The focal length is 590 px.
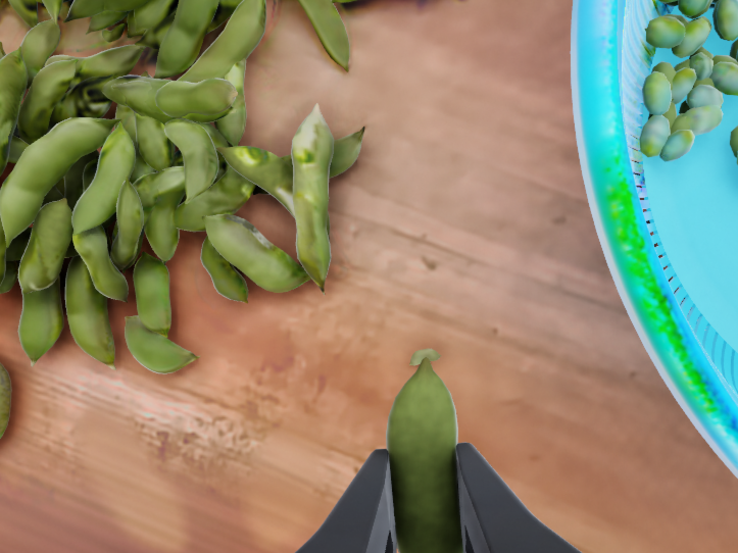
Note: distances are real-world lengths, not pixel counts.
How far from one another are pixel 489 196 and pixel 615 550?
5.34 inches

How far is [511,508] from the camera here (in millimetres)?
79

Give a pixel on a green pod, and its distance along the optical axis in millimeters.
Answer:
(433, 518), 107 millimeters

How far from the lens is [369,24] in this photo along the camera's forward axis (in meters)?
0.222

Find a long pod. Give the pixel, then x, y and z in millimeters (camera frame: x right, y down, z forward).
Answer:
(312, 237), at (-19, -13, 198)

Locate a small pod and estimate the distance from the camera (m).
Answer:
(255, 162), 0.201 m

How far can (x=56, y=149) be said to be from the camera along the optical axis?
0.642ft

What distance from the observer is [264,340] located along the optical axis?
219 millimetres

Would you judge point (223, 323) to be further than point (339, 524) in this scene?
Yes

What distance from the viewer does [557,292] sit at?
0.695ft

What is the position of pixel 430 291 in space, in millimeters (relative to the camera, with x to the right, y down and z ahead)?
(23, 6, 215)

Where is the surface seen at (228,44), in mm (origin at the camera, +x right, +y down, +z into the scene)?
(-49, -81, 210)

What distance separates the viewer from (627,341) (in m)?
0.209

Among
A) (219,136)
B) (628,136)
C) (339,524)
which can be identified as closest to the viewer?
(339,524)

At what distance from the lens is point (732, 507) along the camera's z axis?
20.4 centimetres

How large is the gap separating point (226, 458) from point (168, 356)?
0.141 ft

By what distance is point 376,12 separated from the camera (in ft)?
0.728

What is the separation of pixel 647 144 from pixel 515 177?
4.5cm

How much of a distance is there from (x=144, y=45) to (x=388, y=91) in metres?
0.090

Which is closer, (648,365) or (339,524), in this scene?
(339,524)
